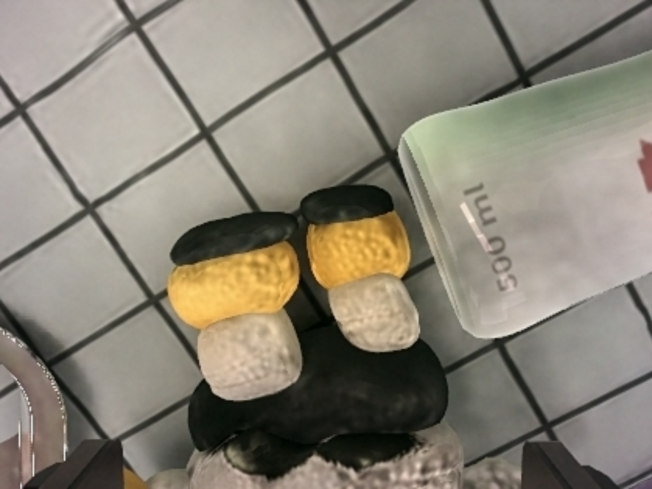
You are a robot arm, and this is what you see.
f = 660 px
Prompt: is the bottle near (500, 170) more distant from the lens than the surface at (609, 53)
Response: no

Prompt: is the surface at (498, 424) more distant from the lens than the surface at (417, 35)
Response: yes

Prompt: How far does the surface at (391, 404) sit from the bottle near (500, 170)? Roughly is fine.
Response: 3 inches

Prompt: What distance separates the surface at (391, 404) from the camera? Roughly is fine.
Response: 7 inches

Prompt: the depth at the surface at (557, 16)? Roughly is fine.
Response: 8 inches

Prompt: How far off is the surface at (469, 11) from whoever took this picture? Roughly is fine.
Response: 8 inches

